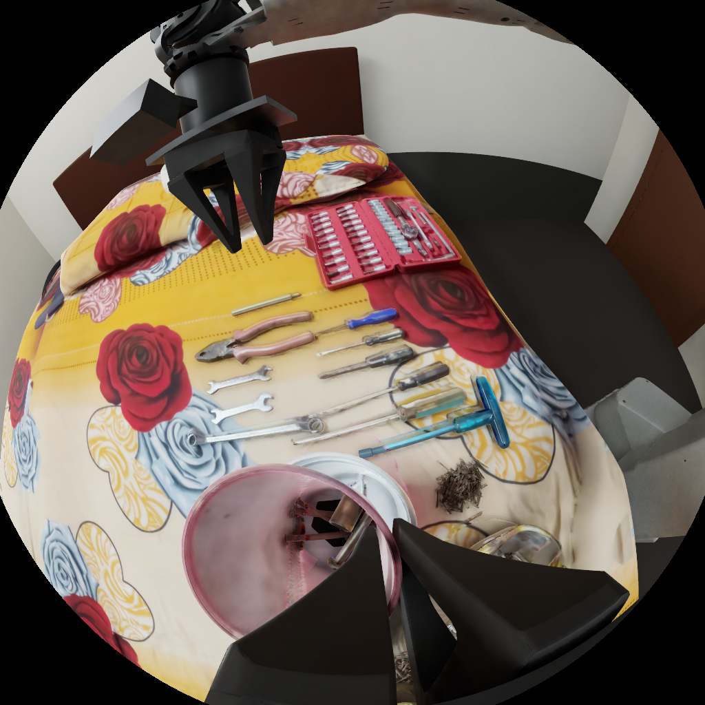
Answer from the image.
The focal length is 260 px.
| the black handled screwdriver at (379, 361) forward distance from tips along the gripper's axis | 10.9 inches |
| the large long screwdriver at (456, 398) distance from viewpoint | 12.6 inches |
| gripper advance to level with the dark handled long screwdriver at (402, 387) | 10.2 inches |
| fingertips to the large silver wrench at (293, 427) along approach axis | 9.8 inches |
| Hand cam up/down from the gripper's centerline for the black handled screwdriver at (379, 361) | up |
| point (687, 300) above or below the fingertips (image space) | above |
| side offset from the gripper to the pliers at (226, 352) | left 8.4 inches |
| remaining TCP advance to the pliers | 12.1 inches |
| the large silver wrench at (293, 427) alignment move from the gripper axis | left 3.5 inches; down 0.9 inches |
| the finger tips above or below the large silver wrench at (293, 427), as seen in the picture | below |
